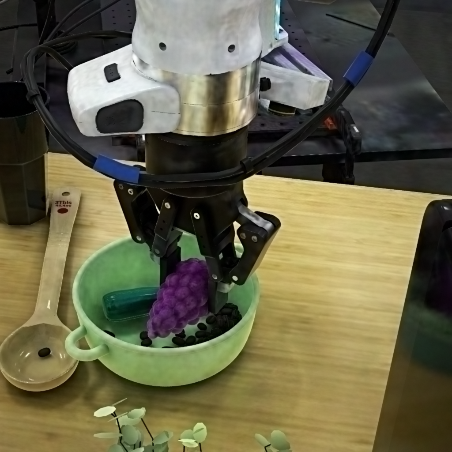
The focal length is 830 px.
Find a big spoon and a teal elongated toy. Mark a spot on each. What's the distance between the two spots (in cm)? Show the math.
Big spoon: pixel (44, 333), depth: about 70.4 cm
Teal elongated toy: pixel (113, 308), depth: about 71.5 cm
Difference in the image plane: about 6.0 cm
Depth difference = 71.5 - 70.4 = 1.1 cm
Total distance = sqrt(difference in the image plane^2 + depth difference^2) = sqrt(6.0^2 + 1.1^2) = 6.1 cm
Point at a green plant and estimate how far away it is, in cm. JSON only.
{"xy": [129, 443], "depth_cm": 38.8}
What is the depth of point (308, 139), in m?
1.08
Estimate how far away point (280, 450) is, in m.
0.41
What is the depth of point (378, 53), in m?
1.29
